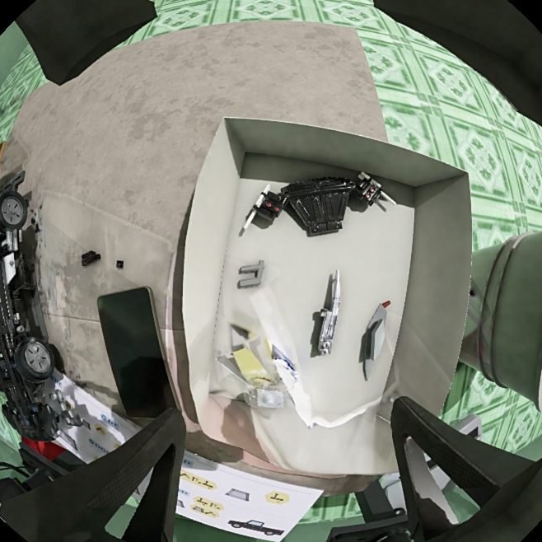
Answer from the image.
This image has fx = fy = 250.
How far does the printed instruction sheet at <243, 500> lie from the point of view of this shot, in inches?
About 9.0 in

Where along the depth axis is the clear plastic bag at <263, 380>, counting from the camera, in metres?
About 0.219 m

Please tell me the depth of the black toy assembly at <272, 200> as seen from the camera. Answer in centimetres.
About 22.5 cm

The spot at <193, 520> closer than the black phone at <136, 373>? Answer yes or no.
No

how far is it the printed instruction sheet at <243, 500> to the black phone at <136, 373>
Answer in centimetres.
About 21.8 cm

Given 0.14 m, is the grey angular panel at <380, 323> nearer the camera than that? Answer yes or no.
No

